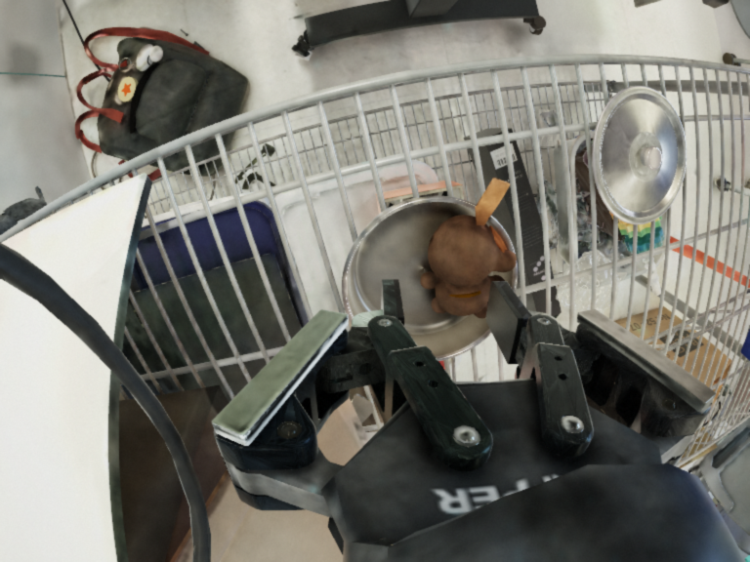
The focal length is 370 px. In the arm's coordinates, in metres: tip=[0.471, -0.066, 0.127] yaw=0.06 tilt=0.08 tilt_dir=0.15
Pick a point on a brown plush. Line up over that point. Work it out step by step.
Brown plush: at (452, 257)
Spot straight below the gripper: (421, 259)
Error right in the image ≈ 0.010 m
Error up in the image ≈ 0.012 m
Image right, in the arm's axes = (cos(yaw), sin(yaw)) = (cos(0.06), sin(0.06)) = (0.998, 0.060)
Image up, in the arm's axes = (-sin(yaw), cos(yaw)) = (-0.060, 0.998)
Move = error right × image right + error up × image up = 0.010 × (0.998, 0.060) + 0.012 × (-0.060, 0.998) = (0.009, 0.013) m
New position = tip + move = (0.471, -0.066) + (0.009, 0.013) = (0.480, -0.053) m
Length of the move = √(0.009² + 0.013²) = 0.016 m
Already lined up (within 0.02 m)? 0.016 < 0.02, so yes
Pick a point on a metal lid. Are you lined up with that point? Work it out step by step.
Metal lid: at (643, 184)
Spot straight below the gripper: (421, 259)
Error right in the image ≈ 0.159 m
Error up in the image ≈ 0.057 m
Image right, in the arm's axes = (cos(yaw), sin(yaw)) = (cos(0.06), sin(0.06)) = (0.998, 0.060)
Image up, in the arm's axes = (-sin(yaw), cos(yaw)) = (-0.060, 0.998)
Move = error right × image right + error up × image up = 0.159 × (0.998, 0.060) + 0.057 × (-0.060, 0.998) = (0.155, 0.066) m
New position = tip + move = (0.471, -0.066) + (0.155, 0.066) = (0.626, 0.000) m
Length of the move = √(0.155² + 0.066²) = 0.168 m
Lined up (within 0.02 m)? 0.168 ≥ 0.02, so no
